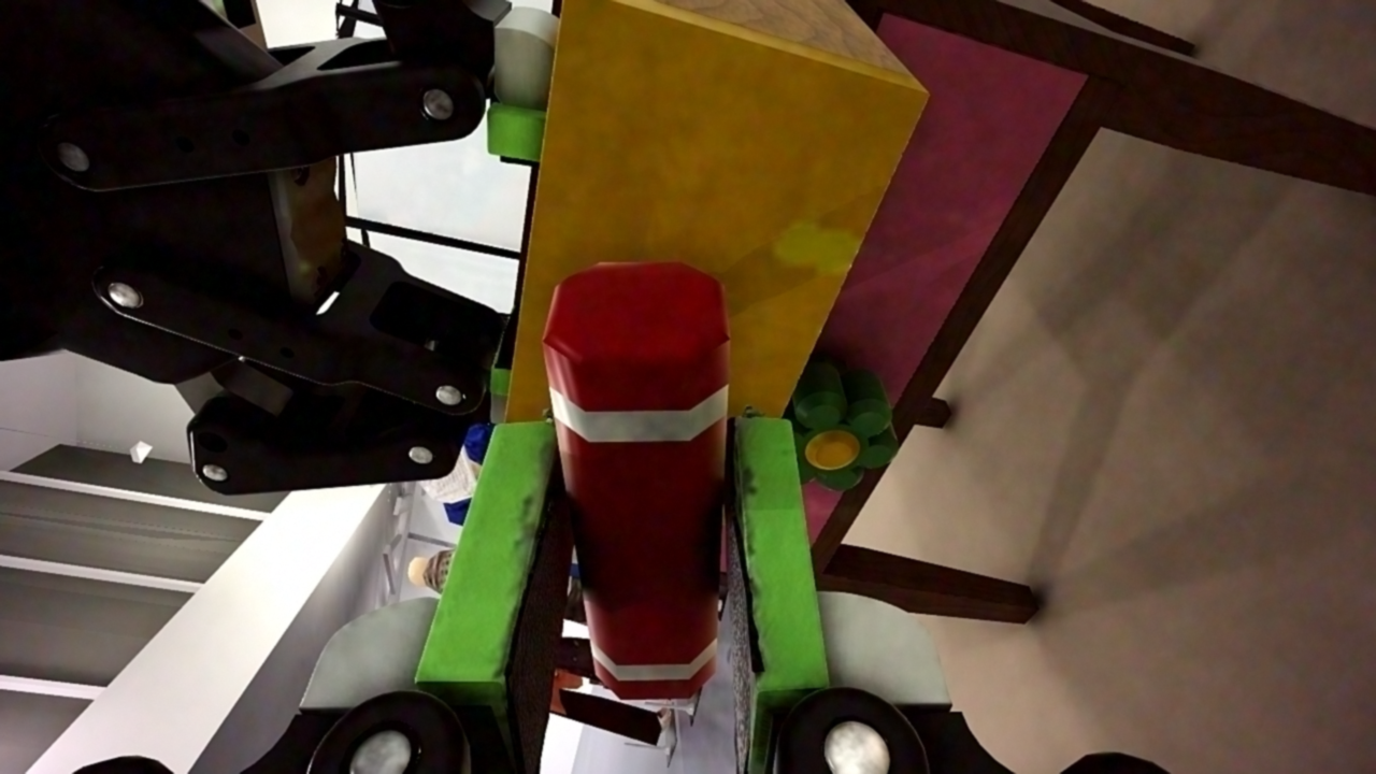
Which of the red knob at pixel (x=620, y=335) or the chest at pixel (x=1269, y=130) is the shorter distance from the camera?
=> red knob
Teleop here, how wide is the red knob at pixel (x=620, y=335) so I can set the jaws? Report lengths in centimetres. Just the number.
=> 1.8
